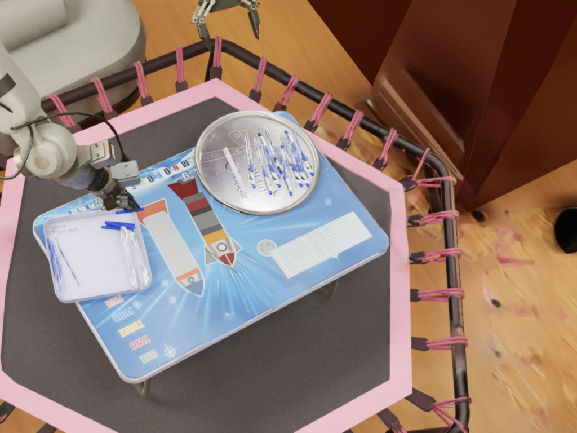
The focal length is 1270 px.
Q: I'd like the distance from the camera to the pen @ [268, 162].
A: 8.6 ft
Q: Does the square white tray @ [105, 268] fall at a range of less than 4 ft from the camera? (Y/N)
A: N
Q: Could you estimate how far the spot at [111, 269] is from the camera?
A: 8.1 ft
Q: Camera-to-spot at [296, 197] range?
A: 8.6 ft
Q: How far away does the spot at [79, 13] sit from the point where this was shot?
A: 10.0 ft
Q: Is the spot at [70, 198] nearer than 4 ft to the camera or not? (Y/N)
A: N
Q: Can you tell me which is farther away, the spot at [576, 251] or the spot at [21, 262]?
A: the spot at [576, 251]
